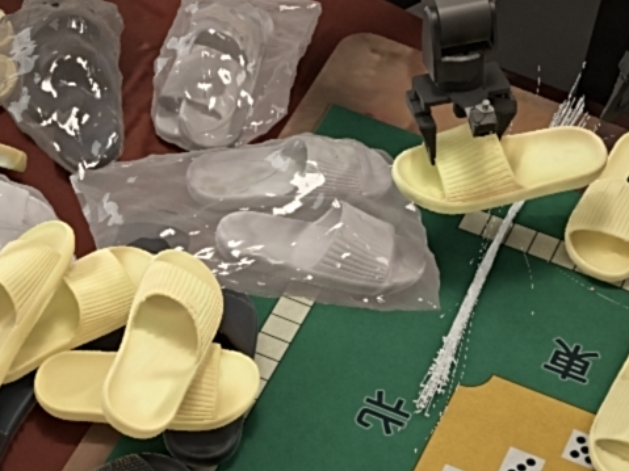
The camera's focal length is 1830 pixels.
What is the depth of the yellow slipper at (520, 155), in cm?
229.6
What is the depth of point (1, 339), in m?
2.094
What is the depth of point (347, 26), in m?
2.531
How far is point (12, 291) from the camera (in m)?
2.064
